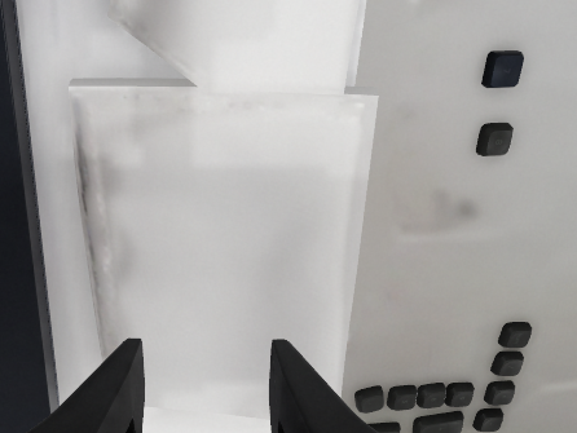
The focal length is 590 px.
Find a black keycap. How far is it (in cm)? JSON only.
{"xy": [489, 138], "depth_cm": 31.1}
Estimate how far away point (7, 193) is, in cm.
13.6
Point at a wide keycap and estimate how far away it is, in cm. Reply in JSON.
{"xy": [422, 428], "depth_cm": 40.2}
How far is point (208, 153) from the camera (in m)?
0.138
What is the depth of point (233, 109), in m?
0.134
